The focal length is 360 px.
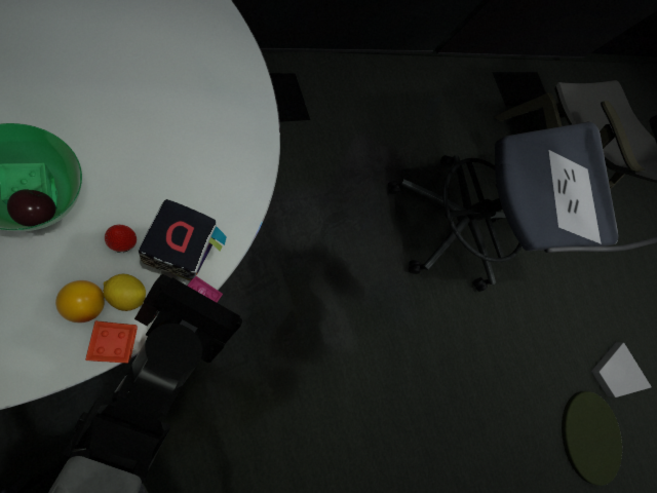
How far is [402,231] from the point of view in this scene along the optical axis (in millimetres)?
1787

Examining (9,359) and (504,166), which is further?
(504,166)

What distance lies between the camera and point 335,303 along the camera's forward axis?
1543 millimetres

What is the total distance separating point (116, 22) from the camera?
2.185 ft

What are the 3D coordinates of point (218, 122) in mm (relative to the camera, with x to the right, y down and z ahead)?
(-217, -243, 709)

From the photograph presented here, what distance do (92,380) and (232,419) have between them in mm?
469

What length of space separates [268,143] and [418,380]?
1308 mm

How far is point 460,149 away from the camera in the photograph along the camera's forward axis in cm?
210.1

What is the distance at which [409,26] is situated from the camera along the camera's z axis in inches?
72.83

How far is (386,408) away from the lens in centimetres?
153.5

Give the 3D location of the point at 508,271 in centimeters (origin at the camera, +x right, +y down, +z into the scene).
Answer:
(99.0, 13.8, 203.9)

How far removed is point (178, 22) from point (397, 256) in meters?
1.30

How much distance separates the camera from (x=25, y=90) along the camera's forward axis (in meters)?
0.57

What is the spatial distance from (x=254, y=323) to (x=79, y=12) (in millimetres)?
1038

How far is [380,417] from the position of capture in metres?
1.51

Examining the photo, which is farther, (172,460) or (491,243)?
(491,243)

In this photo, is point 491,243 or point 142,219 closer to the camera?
point 142,219
